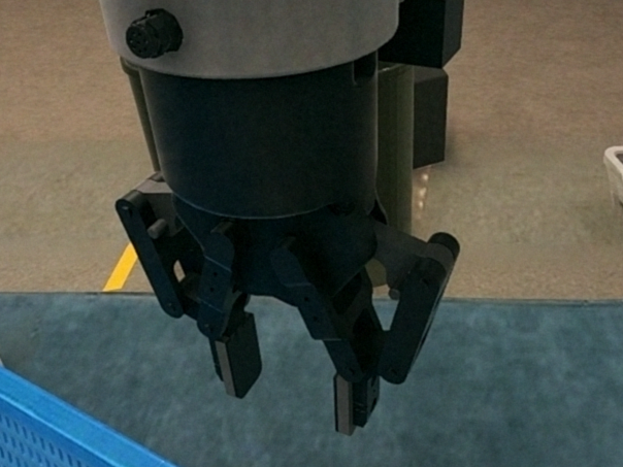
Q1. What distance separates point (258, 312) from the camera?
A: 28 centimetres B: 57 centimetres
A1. B: 57 centimetres

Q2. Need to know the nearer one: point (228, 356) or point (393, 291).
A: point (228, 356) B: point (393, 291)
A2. B: point (393, 291)

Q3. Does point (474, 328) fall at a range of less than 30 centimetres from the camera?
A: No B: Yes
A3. A: No

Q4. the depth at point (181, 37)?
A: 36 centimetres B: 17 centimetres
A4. B: 17 centimetres

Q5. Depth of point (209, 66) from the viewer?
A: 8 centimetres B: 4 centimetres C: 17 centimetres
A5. C: 17 centimetres

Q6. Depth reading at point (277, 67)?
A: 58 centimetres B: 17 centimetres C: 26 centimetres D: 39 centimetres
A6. B: 17 centimetres

